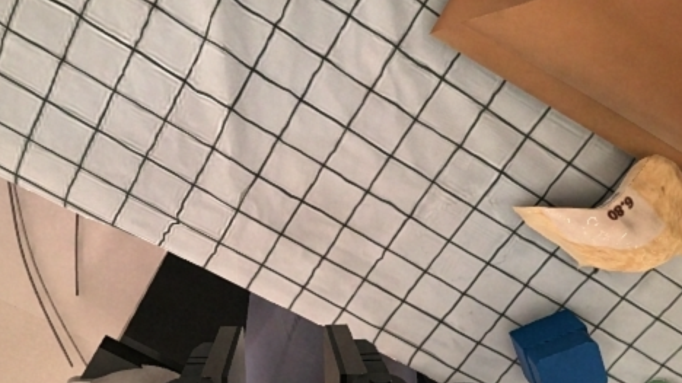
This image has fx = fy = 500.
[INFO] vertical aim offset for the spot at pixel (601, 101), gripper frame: Up by 9 centimetres
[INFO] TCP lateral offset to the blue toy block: Right by 26 centimetres
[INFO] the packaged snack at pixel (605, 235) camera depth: 43 centimetres
